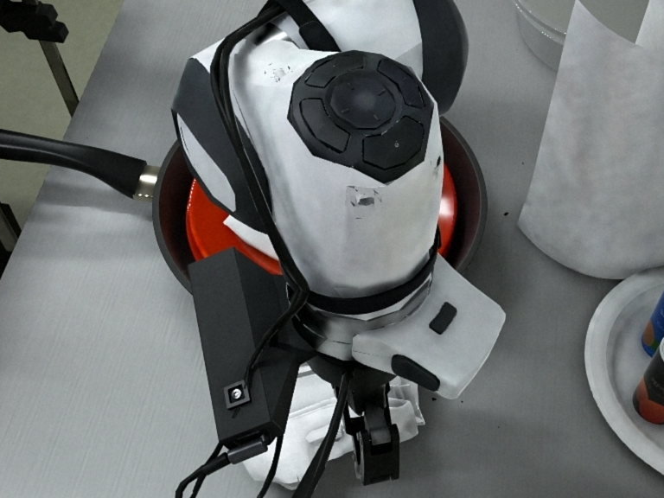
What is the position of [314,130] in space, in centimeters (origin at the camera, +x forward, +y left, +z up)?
(44.3, 0.8, 5.5)

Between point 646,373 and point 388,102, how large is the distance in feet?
1.444

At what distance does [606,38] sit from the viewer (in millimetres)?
697

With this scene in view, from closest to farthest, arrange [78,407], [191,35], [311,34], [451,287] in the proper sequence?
[311,34] → [451,287] → [78,407] → [191,35]

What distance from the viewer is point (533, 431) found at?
81.0 centimetres

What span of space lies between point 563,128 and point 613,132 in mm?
52

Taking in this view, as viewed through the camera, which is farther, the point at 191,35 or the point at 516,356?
the point at 191,35

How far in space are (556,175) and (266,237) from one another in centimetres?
26.9

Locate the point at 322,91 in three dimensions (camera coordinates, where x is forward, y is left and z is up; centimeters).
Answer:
(45.2, 0.4, 7.5)

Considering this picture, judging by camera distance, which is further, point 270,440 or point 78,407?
point 78,407

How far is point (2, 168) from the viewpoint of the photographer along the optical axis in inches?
86.74

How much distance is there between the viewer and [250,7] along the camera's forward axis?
1129 millimetres

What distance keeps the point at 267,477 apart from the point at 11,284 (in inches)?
16.39

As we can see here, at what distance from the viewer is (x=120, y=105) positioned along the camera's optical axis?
1.038m

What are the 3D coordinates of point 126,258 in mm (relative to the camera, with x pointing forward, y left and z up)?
(919, 200, -10)

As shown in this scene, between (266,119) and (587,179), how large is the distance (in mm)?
405

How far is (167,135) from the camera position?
3.321 feet

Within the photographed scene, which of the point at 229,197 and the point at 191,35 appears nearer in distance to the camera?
the point at 229,197

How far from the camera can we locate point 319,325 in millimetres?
546

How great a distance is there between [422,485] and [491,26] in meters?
0.566

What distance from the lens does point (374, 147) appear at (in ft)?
1.450

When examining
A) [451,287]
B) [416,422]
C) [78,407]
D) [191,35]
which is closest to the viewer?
[451,287]

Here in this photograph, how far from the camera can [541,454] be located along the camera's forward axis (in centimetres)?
79.8
